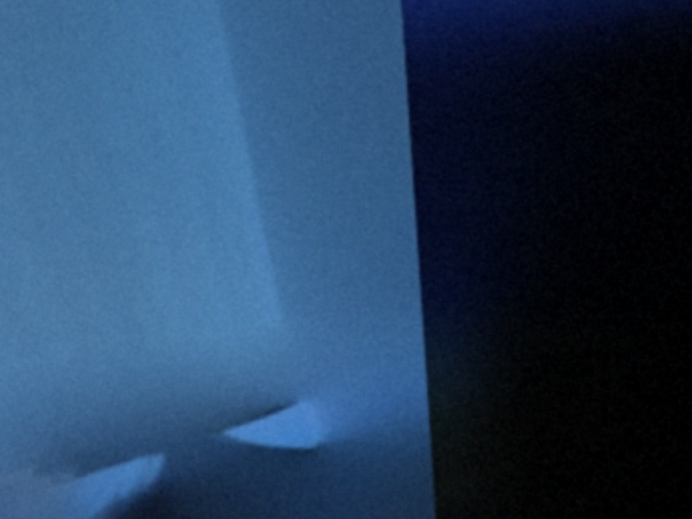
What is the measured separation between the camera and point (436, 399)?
2.446 meters

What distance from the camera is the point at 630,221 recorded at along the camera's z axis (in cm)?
214.5

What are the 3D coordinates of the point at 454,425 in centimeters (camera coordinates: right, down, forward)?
(8.6, 13.2, 251.7)

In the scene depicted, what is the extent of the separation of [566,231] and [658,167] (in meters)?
0.108

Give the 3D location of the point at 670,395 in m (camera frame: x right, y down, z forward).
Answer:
(0.259, 0.109, 2.539)

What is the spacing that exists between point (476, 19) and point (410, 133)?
15.7cm

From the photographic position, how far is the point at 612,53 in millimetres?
1871

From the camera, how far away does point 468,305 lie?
2.252 m

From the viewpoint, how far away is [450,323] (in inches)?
89.84

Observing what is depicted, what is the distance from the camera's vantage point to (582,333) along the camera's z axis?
2.354m

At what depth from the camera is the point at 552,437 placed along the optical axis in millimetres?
2594

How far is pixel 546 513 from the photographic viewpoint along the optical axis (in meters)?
2.812

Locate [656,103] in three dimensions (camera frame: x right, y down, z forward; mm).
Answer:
(191, -96, 1955)

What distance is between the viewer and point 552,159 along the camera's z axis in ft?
6.608

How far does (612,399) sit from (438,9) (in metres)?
0.809

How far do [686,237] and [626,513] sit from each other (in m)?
0.707
